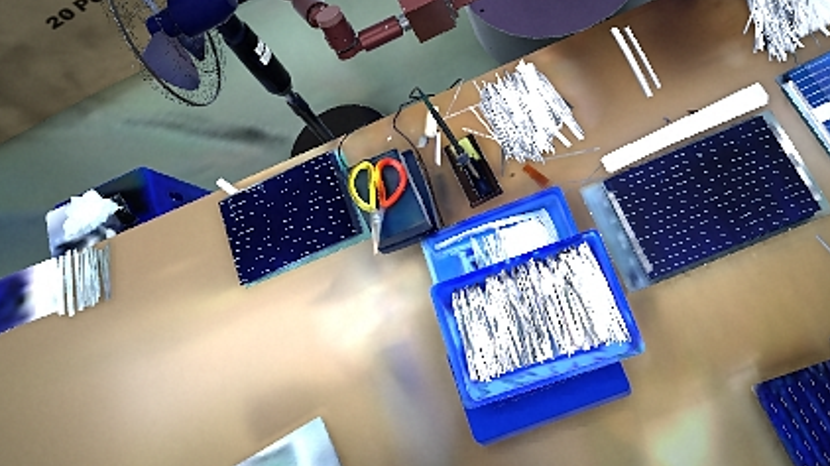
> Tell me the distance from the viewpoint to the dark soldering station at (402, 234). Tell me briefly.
The dark soldering station at (402, 234) sits about 5.7 feet away.
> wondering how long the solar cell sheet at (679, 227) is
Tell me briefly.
Approximately 1.1 feet.
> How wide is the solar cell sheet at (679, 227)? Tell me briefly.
Close to 0.6 feet.
